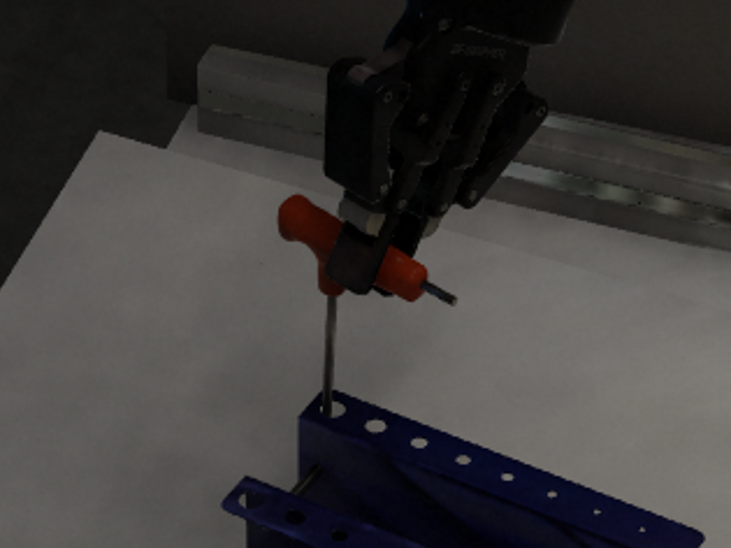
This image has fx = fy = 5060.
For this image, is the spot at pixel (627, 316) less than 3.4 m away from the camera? yes
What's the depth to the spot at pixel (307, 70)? 2.48 m
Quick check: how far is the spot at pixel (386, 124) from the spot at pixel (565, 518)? 0.20 m
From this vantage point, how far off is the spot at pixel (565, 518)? 2.16 m
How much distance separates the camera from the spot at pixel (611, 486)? 2.29 m
